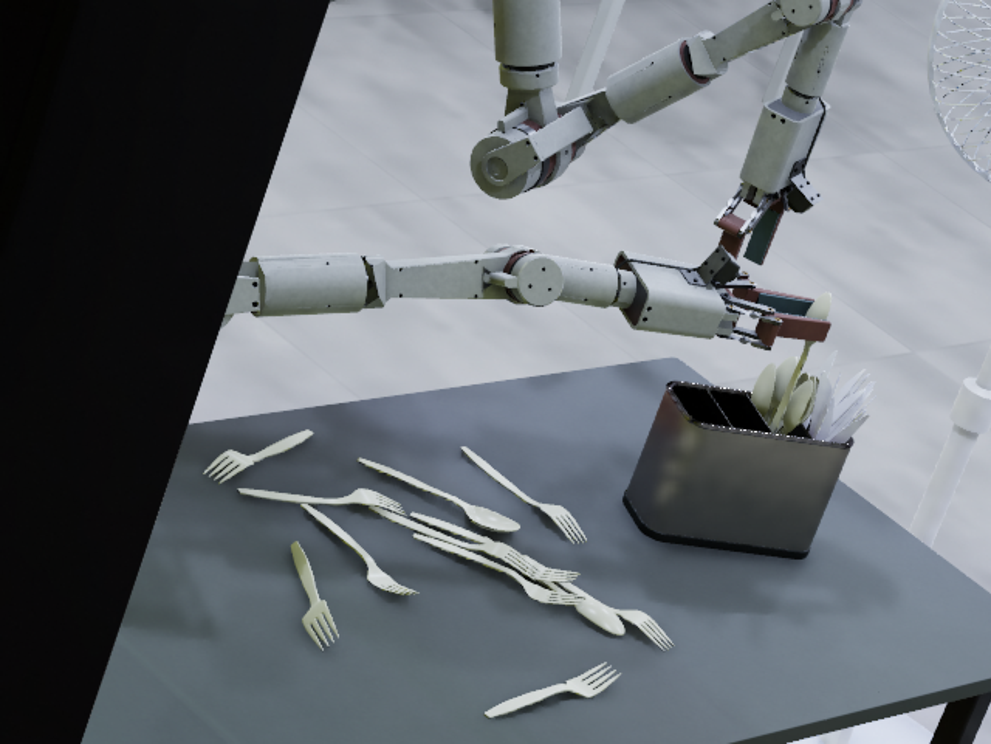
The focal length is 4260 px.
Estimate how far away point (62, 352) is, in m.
2.88
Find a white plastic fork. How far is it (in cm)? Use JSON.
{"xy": [355, 498], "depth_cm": 390.2}
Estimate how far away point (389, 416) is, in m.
4.10
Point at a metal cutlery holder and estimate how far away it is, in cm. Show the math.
Position in the image: (759, 487)
Opposite edges: (645, 443), (823, 513)
Size in the image = √((823 − 645)² + (513 − 443)²) = 191 px
True size ≈ 18.7 cm
Depth = focal length × true size / size in the image = 4260 × 18.7 / 191 = 417.1 cm
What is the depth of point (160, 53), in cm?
278.8
